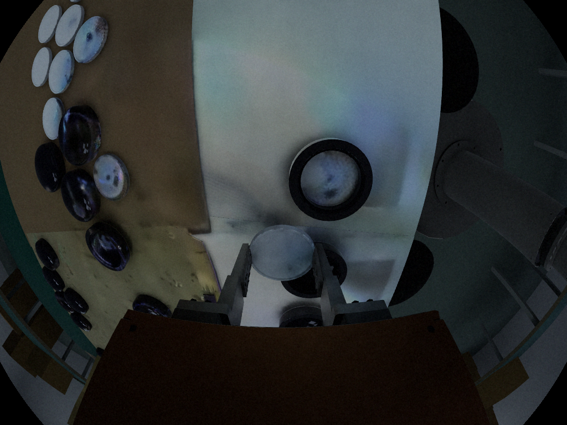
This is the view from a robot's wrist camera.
The extra depth of the black button at pixel (54, 277) over the round black disc at pixel (326, 144) is 10 cm.
The extra depth of the white disc at pixel (279, 245) over point (140, 348) is 9 cm.
Point (361, 11) appears at a camera distance of 11 cm.
The range from the camera to point (429, 100) is 14 cm.
The nearer to the camera, of point (258, 201) and point (276, 76), is point (276, 76).
The segment joining the white disc at pixel (279, 245) and point (429, 100) has a length of 18 cm.
